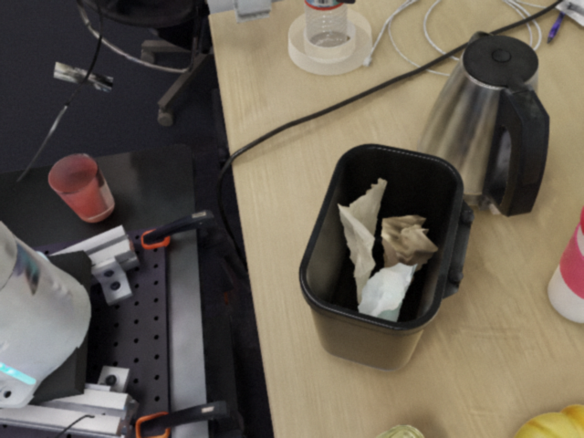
[request] What's the camera depth reading for the black power cord near <335, 106>? I need it in cm. Roughly is fine. Use a full sentence.
[reply] Relative to the camera, the black power cord near <335, 106> sits at a depth of 79 centimeters.
[request] Which is the closer of the two, the red cup near <76, 180> or the spot at pixel <67, 128>? Use a full sentence.
[reply] From the camera's viewpoint, the closer of the red cup near <76, 180> and the spot at pixel <67, 128> is the red cup near <76, 180>.
[request] Estimate how far the black power cord near <335, 106> lies from the red cup near <76, 180> in the physical scene. I need it in cm. Roughly is fine. Use a full sentence.
[reply] The 3D distance between the red cup near <76, 180> and the black power cord near <335, 106> comes to 39 centimeters.
[request] The spot at pixel <370, 329> is how far from the camera? I need it in cm. Roughly is fine. Use a full sentence.
[reply] The scene depth at the spot at pixel <370, 329> is 48 centimeters.
